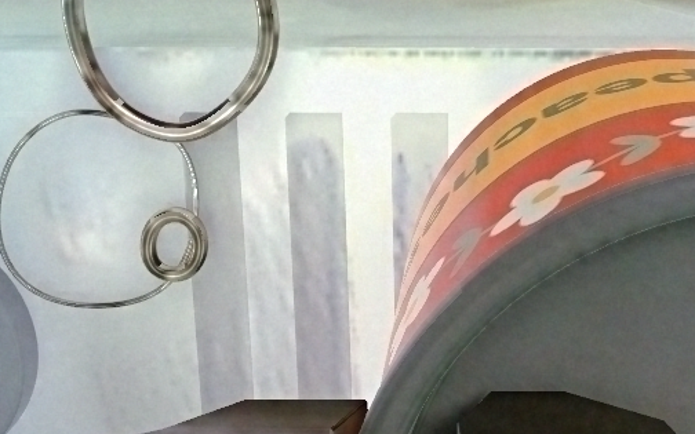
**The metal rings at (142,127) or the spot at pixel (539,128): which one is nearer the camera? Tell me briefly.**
The spot at pixel (539,128), it seems.

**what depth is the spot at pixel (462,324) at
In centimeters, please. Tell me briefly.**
Roughly 7.4 centimetres from the viewpoint.

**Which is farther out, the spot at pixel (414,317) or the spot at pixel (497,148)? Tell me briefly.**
It would be the spot at pixel (497,148).

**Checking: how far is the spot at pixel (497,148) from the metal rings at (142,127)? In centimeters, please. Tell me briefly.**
Close to 9.9 centimetres.

